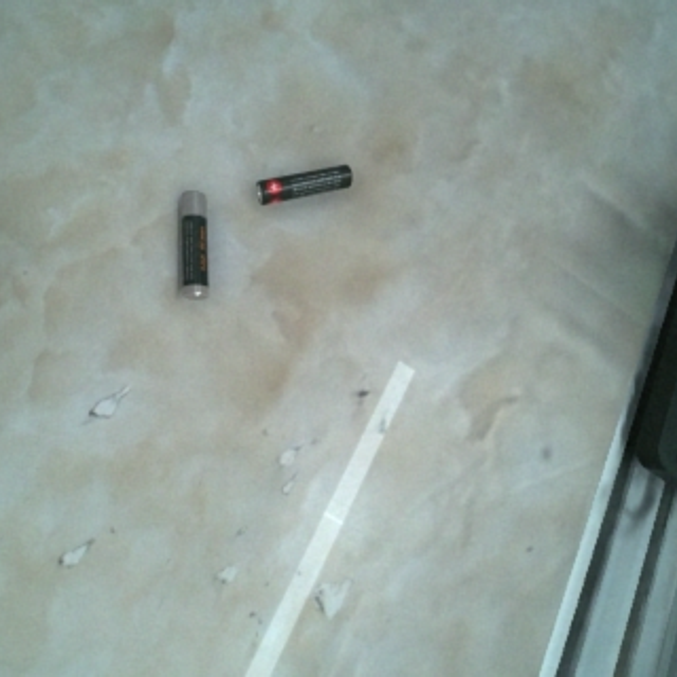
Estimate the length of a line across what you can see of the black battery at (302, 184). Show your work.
True size ≈ 4.5 cm
Edges: (256, 194), (353, 174)
Apparent size = √((353 - 256)² + (194 - 174)²) = 99 px
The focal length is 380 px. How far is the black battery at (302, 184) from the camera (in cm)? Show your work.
Distance = focal length × true size / apparent size = 380 × 4.5 / 99 = 17.3 cm
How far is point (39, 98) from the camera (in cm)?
15.5
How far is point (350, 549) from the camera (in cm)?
15.7
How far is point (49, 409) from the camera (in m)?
0.140
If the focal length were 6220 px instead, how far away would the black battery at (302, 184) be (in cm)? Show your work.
Distance = focal length × true size / apparent size = 6220 × 4.5 / 99 = 282.7 cm
